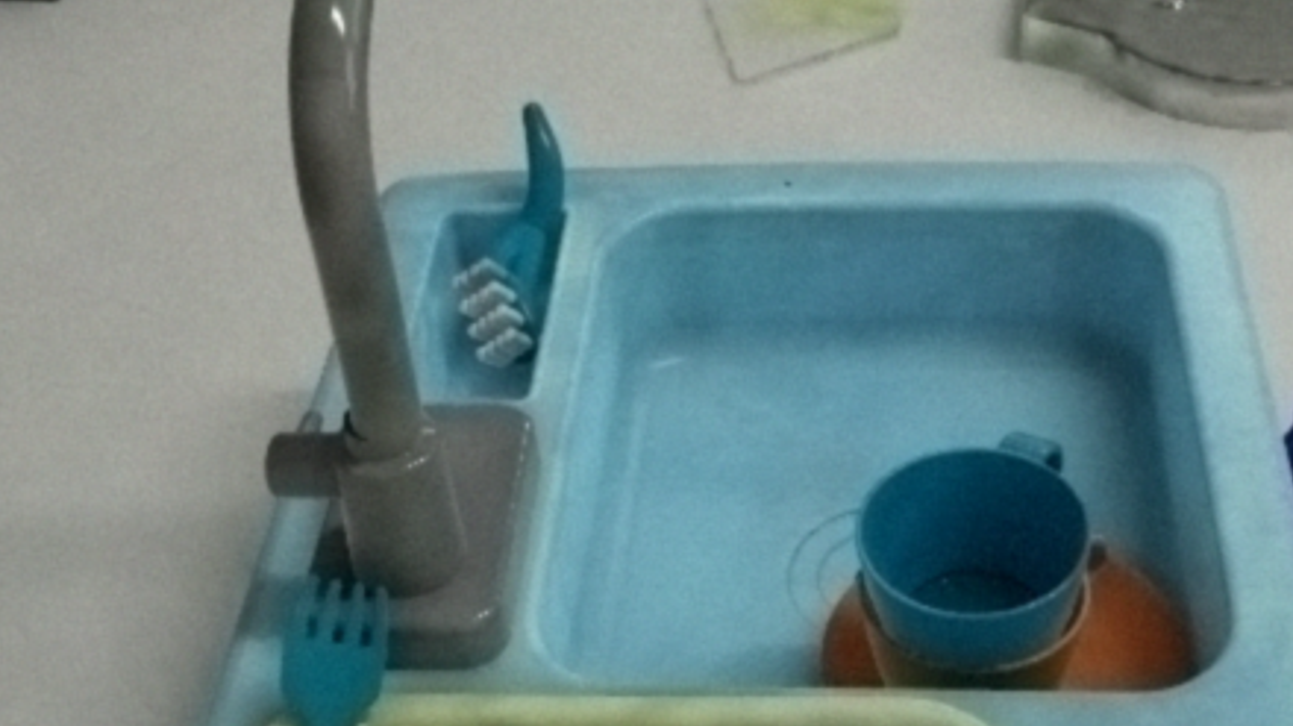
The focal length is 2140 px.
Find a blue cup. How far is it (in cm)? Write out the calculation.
Position in the image: (968, 554)
Endpoints: (867, 582), (1090, 529)
Size in the image = sqrt((1090 - 867)^2 + (582 - 529)^2) = 229 px
Actual size: about 5.8 cm
Depth = focal length * actual size / size in the image = 2140 * 5.8 / 229 = 54.2 cm
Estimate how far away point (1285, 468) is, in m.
0.554
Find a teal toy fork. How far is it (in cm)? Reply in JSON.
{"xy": [357, 674], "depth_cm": 49.7}
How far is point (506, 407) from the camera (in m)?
0.571
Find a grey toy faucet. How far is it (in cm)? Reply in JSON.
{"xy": [415, 495], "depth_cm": 50.1}
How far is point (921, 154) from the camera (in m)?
0.848
